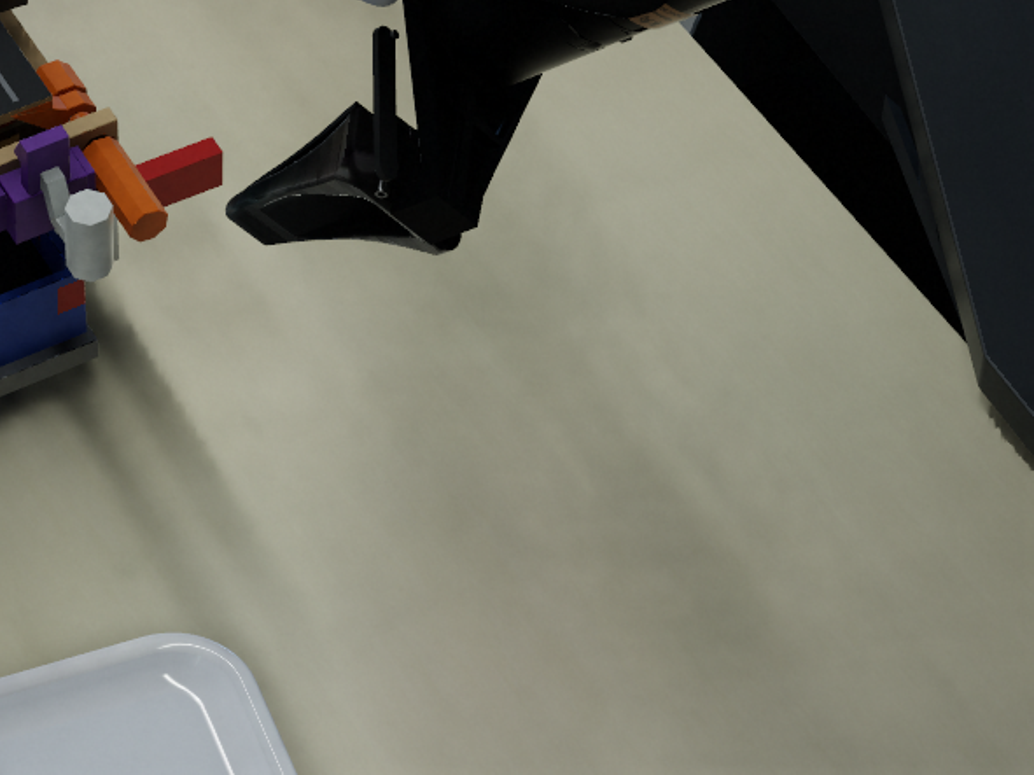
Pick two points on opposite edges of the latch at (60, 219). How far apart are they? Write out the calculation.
Actual size ≈ 5.3 cm
Edge pixels: (19, 142), (94, 281)
Apparent size = √((94 - 19)² + (281 - 142)²) = 158 px
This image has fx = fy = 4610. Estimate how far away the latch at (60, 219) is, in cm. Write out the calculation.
Depth = focal length × actual size / apparent size = 4610 × 5.3 / 158 = 154.6 cm
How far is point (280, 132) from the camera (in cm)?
177.1
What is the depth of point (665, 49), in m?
1.803
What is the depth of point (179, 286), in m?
1.719
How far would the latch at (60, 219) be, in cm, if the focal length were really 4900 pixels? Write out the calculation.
Depth = focal length × actual size / apparent size = 4900 × 5.3 / 158 = 164.4 cm
